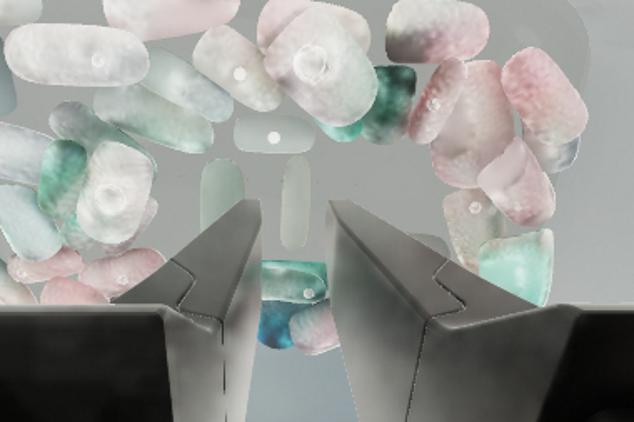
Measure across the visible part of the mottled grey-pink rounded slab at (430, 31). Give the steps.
Actual size ≈ 1.8 cm
Opposite edges: (385, 31), (488, 31)
Apparent size = 488 - 385 = 103 px
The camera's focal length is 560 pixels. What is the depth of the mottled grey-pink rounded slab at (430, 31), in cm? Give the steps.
Distance from the camera = focal length × actual size / apparent size = 560 × 1.8 / 103 = 9.8 cm
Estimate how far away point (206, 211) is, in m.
0.120
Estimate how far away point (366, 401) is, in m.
0.086
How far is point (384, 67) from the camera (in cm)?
10.2
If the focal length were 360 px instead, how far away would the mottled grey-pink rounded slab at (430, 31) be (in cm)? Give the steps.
Distance from the camera = focal length × actual size / apparent size = 360 × 1.8 / 103 = 6.3 cm
